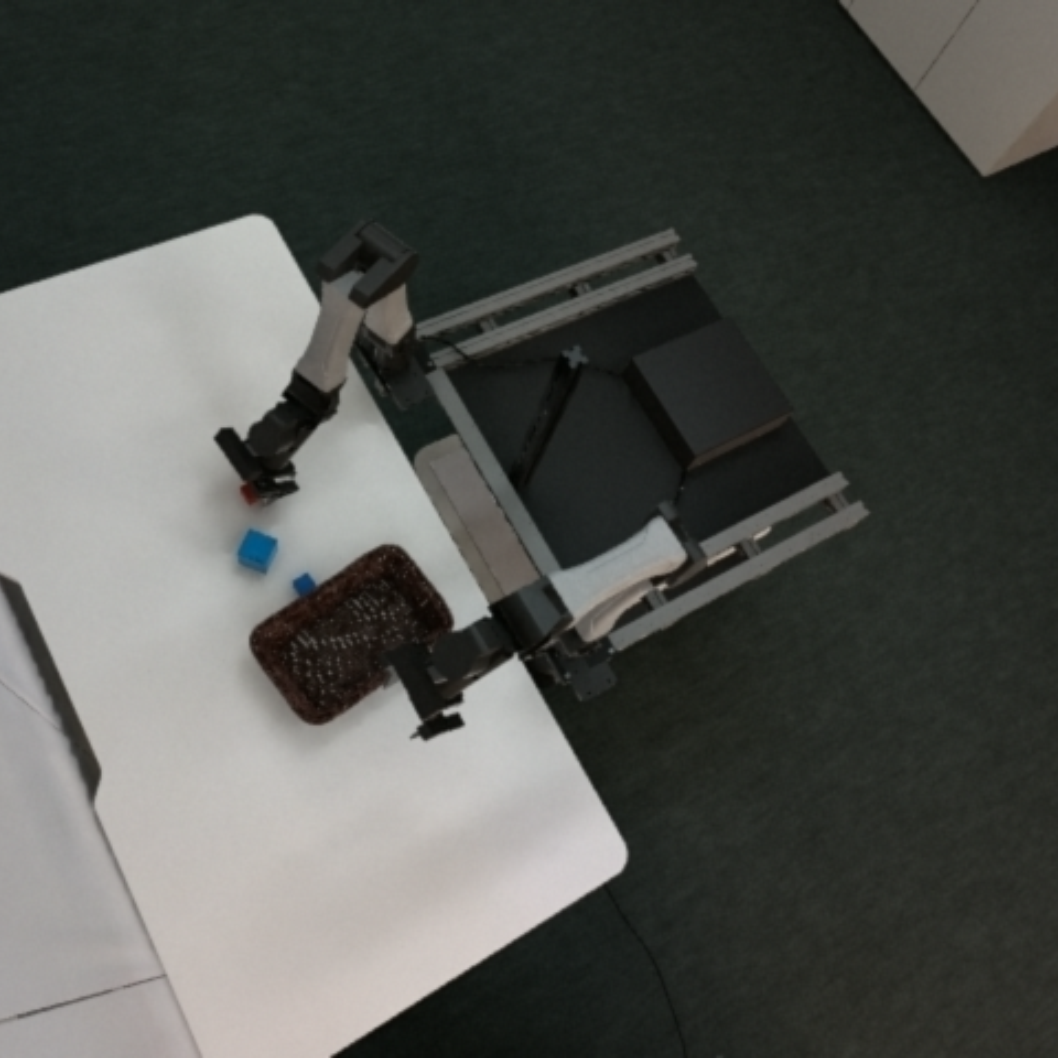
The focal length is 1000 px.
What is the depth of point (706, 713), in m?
2.553
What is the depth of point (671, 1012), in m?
2.270
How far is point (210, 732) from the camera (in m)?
1.587
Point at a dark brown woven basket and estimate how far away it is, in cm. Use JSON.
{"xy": [395, 583], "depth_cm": 172.8}
